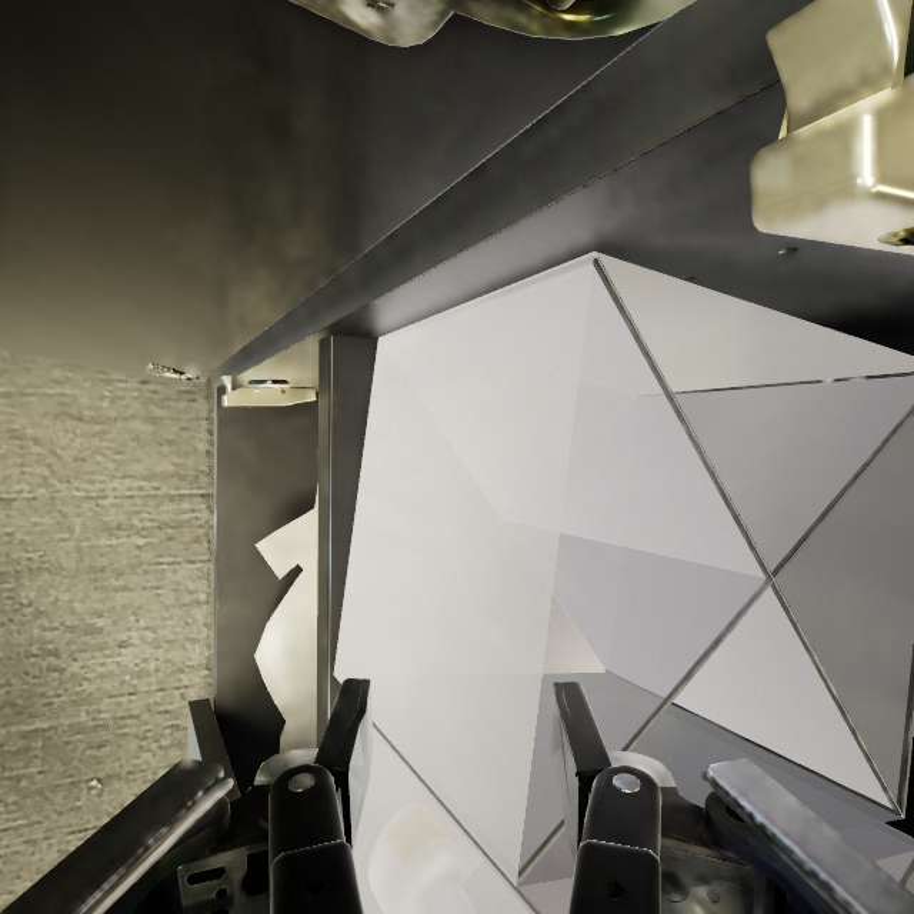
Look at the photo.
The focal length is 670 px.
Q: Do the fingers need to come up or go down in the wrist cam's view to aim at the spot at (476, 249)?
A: up
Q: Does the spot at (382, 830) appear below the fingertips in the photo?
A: yes
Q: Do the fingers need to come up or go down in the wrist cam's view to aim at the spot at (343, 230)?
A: up
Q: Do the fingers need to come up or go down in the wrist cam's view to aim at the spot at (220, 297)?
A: up
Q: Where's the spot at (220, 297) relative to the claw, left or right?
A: left
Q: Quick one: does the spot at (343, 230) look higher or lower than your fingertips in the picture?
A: higher
